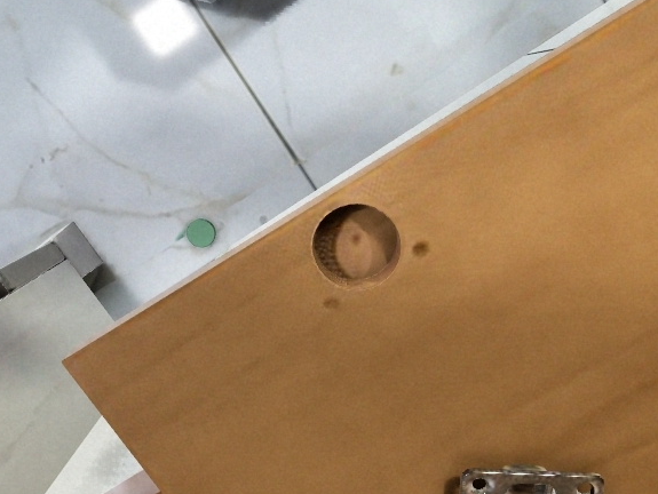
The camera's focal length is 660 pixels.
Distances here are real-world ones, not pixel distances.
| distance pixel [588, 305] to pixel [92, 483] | 279 millimetres |
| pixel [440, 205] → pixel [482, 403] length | 66 millimetres |
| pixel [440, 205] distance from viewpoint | 196 millimetres |
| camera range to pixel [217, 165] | 1132 millimetres |
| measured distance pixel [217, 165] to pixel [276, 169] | 100 millimetres |
